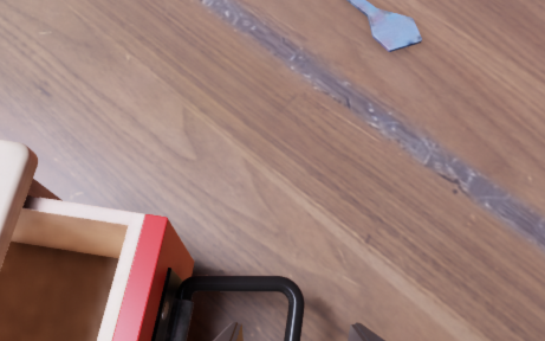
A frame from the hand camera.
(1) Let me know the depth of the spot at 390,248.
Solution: 28.0 cm.
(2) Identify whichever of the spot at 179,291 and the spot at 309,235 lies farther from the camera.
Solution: The spot at 309,235.
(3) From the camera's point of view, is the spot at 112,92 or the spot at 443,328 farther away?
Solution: The spot at 112,92.
